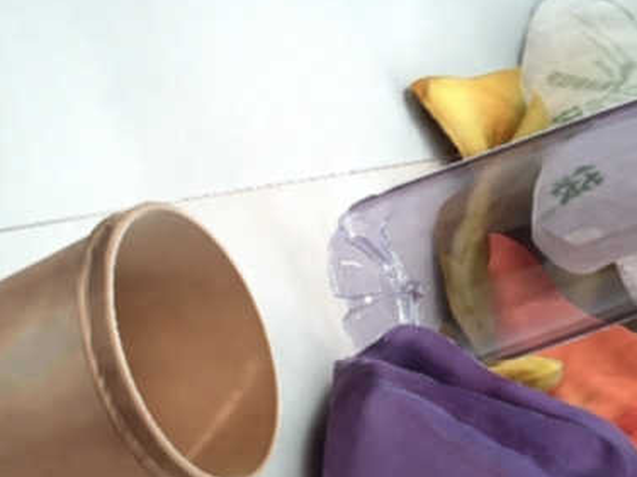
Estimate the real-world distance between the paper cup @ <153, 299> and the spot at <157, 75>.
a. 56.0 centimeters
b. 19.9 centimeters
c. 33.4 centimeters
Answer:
b
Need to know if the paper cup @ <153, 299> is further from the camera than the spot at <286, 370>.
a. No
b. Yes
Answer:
a
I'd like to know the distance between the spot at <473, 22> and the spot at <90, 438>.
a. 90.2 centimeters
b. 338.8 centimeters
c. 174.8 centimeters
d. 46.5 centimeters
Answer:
d
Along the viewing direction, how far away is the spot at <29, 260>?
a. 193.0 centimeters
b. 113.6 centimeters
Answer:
b
